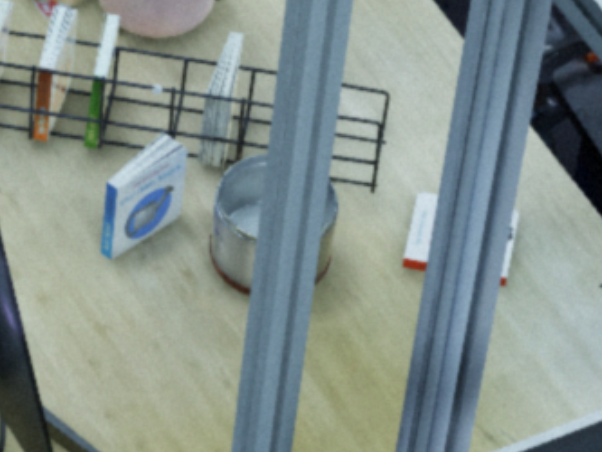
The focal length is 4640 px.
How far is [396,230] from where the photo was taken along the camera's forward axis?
4433 millimetres

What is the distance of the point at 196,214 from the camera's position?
14.511 ft

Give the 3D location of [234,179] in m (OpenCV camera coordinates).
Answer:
(-0.063, -0.043, 4.364)

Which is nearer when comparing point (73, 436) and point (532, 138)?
point (73, 436)

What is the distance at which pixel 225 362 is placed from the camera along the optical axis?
4.301 metres

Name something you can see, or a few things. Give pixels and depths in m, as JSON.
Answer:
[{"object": "white book", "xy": [62, 51], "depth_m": 4.418}, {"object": "rack", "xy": [103, 80], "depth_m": 4.378}]

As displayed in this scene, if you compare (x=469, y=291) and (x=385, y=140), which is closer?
(x=469, y=291)

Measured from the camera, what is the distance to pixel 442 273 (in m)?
3.326

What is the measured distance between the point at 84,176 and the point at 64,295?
15.4cm

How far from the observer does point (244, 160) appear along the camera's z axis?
435.9 cm

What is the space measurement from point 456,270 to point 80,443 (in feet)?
3.171

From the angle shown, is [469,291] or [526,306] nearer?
[469,291]

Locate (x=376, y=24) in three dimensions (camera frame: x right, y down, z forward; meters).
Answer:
(0.076, -0.201, 4.618)

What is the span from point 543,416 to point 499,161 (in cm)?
108.4

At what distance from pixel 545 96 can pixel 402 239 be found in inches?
12.84

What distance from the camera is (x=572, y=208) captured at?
14.679ft

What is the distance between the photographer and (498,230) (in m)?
3.278

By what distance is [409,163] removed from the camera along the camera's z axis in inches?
176.93
